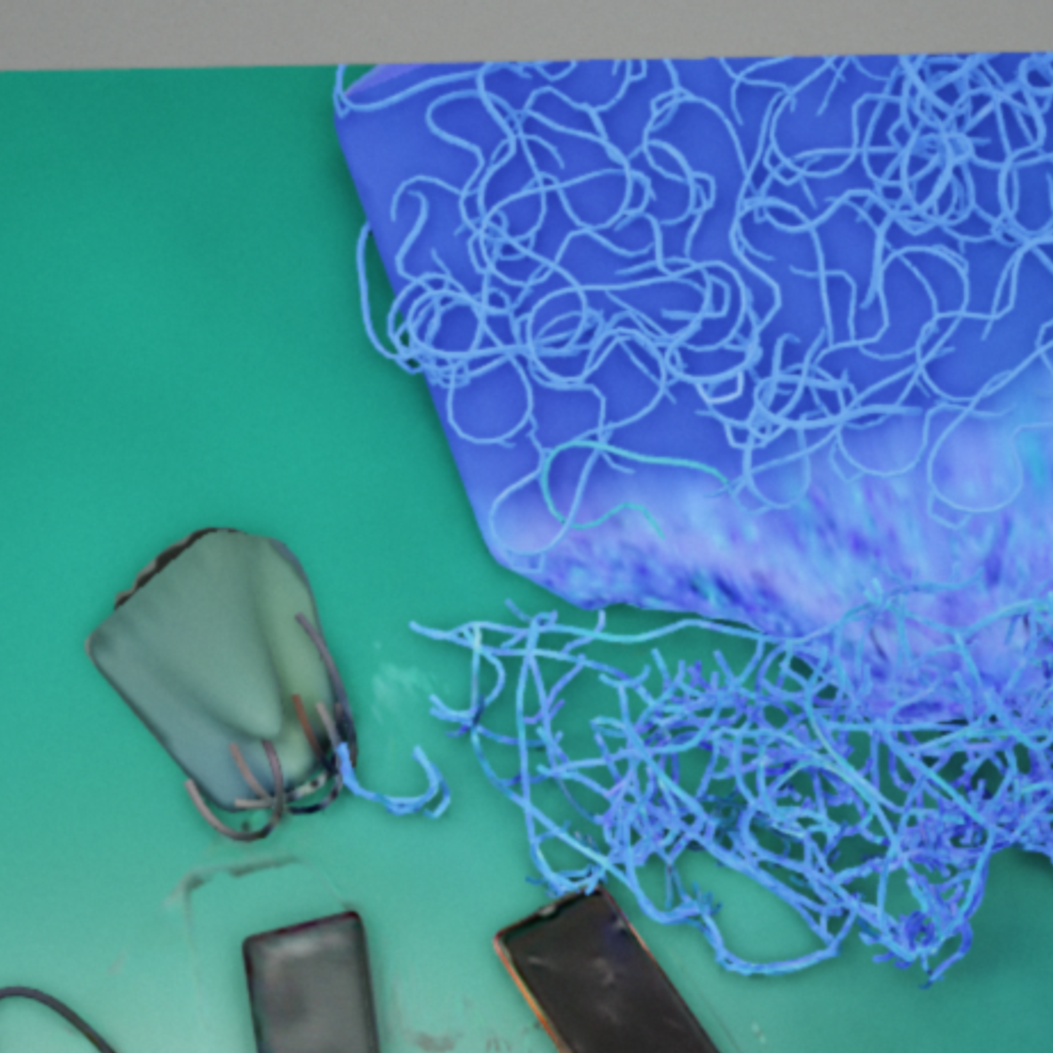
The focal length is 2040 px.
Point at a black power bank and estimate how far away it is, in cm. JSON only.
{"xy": [288, 1019], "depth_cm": 118.3}
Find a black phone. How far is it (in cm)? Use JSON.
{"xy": [617, 1042], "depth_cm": 122.0}
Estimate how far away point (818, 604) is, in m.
1.281
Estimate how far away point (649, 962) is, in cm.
124.3
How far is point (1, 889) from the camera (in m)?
1.220
